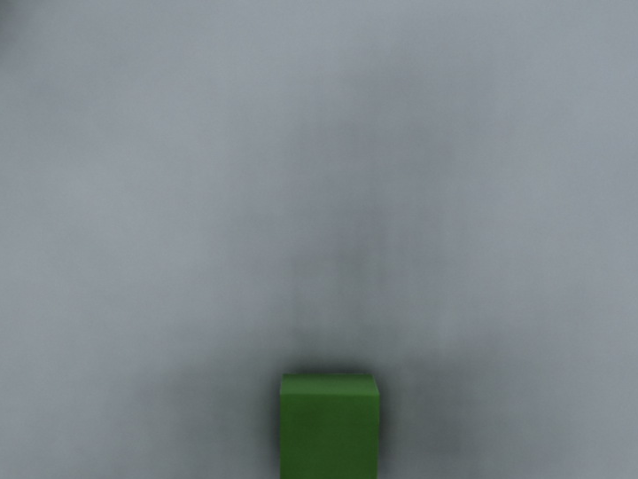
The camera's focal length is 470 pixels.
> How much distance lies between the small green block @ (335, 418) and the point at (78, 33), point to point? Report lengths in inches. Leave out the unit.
5.3
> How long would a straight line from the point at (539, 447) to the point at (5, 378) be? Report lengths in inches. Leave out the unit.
6.9
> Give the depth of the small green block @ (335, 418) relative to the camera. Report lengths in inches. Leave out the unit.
5.4
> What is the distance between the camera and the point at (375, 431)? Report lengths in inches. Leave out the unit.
5.5
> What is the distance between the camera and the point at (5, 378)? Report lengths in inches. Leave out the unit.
5.9
